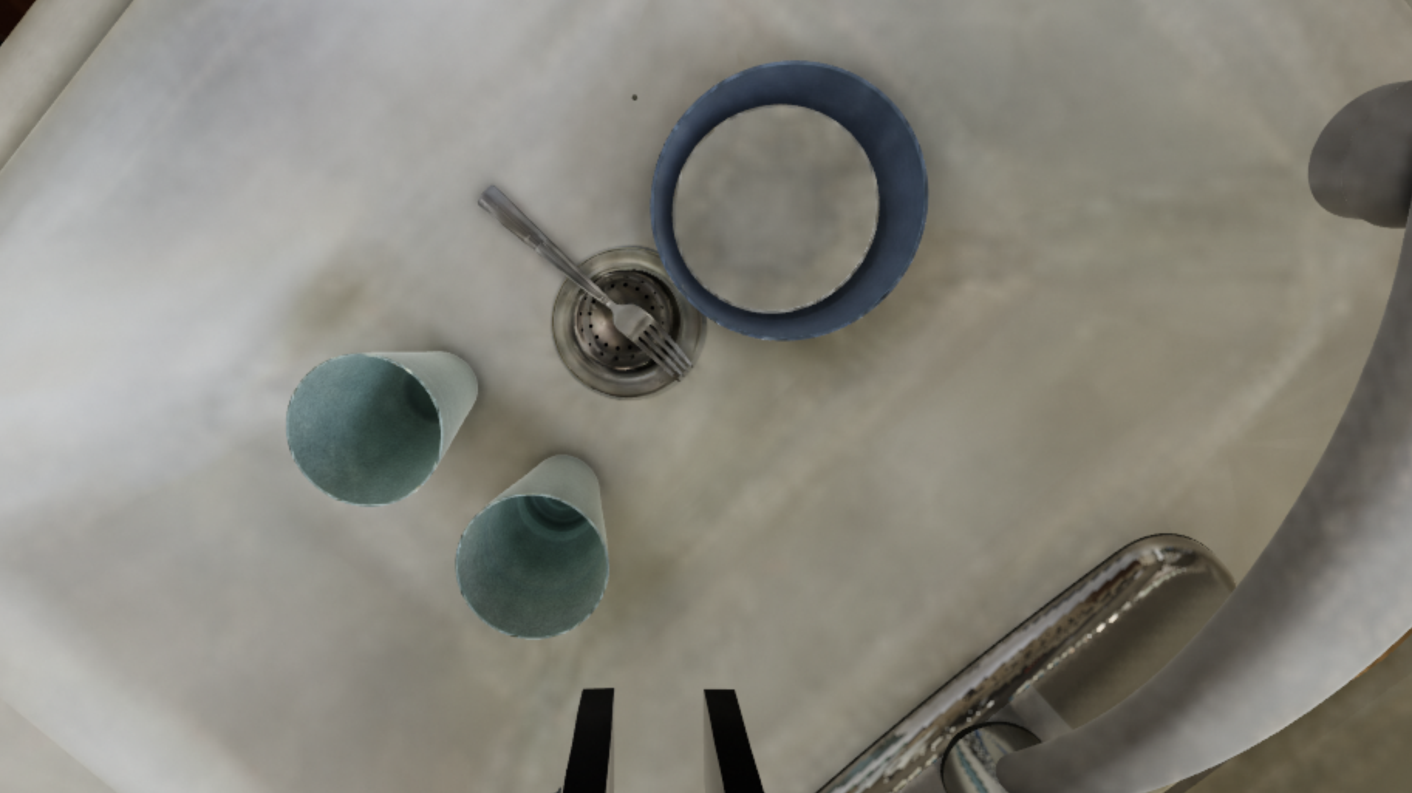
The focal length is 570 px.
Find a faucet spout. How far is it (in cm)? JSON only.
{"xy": [1262, 682], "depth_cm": 12.1}
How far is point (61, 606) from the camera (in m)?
0.277
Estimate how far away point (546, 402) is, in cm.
44.9
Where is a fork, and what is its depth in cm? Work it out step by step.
Pixel: (511, 217)
Opposite edges: (485, 190), (688, 370)
Size in the image = sqrt((688 - 485)^2 + (370 - 190)^2) = 271 px
True size: about 20.1 cm
Distance = focal length * true size / size in the image = 570 * 20.1 / 271 = 42.3 cm
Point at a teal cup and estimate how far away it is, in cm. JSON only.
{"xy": [345, 407], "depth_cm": 37.1}
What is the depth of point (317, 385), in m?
0.335
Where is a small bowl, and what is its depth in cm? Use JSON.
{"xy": [752, 229], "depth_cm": 41.5}
